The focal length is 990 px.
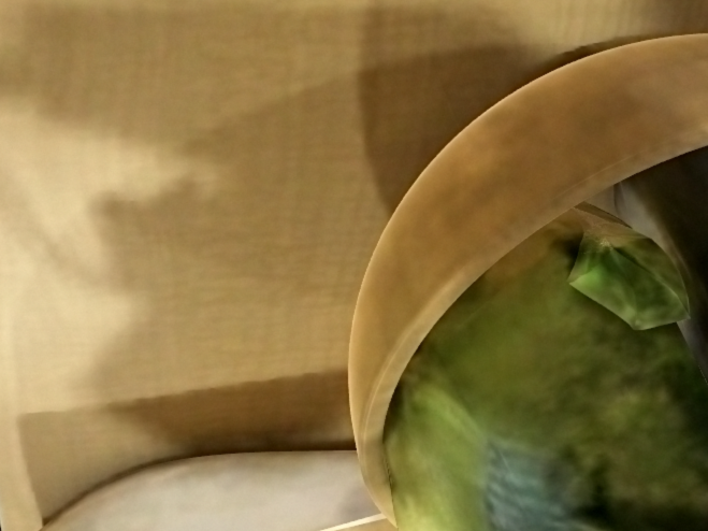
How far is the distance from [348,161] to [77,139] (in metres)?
0.119

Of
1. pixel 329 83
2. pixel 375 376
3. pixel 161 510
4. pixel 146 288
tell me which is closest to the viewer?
pixel 375 376

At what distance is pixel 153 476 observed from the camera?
548 mm

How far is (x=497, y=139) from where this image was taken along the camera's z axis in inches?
13.64

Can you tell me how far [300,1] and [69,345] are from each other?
213 millimetres

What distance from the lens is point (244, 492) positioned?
54.3 centimetres

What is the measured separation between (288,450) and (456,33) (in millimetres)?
287

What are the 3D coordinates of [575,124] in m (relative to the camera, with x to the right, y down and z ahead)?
(0.073, -0.047, 0.326)

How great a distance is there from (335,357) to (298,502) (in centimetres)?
8.3

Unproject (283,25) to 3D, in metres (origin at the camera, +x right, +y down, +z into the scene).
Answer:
(-0.028, -0.096, 0.393)

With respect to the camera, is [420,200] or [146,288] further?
[146,288]

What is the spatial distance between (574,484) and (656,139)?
163 millimetres

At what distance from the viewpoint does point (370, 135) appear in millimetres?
441

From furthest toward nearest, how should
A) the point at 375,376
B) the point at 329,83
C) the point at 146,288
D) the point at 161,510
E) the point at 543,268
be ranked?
the point at 161,510 > the point at 146,288 > the point at 329,83 > the point at 543,268 > the point at 375,376

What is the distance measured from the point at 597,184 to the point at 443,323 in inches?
4.21

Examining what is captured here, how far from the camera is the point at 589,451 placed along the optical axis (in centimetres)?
39.8

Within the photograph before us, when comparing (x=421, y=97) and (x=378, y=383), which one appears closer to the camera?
(x=378, y=383)

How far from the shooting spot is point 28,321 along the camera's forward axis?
47.3 cm

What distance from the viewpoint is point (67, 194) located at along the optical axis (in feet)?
1.400

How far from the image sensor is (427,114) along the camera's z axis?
0.440m

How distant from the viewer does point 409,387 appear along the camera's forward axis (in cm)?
38.3

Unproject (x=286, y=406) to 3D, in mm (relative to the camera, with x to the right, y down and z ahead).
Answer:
(-39, 81, 562)

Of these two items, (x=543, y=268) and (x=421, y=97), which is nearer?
(x=543, y=268)
